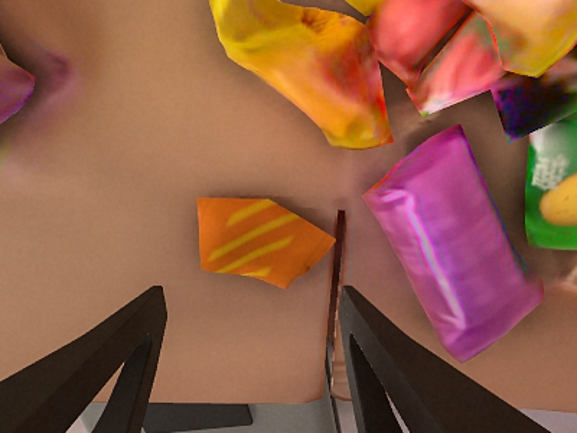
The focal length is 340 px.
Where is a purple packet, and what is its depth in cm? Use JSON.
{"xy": [455, 256], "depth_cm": 11.8}
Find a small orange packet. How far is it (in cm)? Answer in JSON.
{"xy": [271, 235], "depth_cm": 12.6}
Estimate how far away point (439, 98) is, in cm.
10.5
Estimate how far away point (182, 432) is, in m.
0.621
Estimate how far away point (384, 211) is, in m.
0.121
